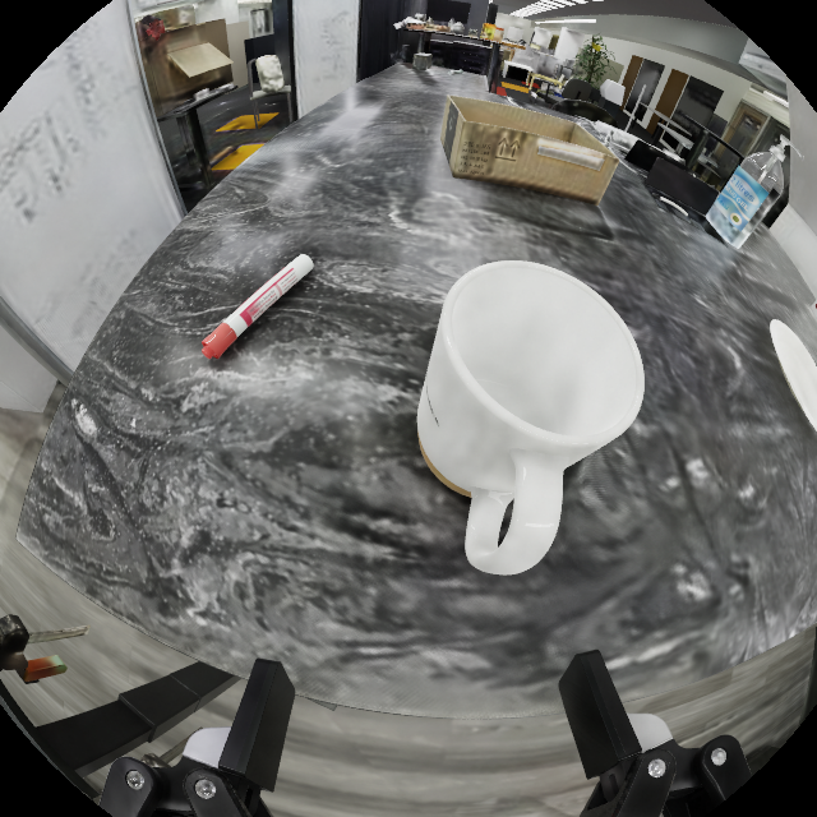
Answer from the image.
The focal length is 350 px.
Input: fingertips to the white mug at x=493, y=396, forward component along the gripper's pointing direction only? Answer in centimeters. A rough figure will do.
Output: 15 cm
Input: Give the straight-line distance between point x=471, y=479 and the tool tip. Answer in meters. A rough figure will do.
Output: 0.08 m
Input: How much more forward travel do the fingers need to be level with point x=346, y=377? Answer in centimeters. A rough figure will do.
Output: 17 cm
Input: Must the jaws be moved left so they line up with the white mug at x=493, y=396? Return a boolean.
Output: False
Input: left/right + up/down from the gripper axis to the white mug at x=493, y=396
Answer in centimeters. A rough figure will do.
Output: 5 cm to the right, 4 cm up
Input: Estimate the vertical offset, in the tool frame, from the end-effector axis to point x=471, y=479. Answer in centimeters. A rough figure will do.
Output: 2 cm up
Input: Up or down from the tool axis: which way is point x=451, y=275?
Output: Up
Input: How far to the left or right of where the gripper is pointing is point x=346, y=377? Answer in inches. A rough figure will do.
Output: 2 in to the left
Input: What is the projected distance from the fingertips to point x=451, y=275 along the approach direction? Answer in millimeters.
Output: 253 mm
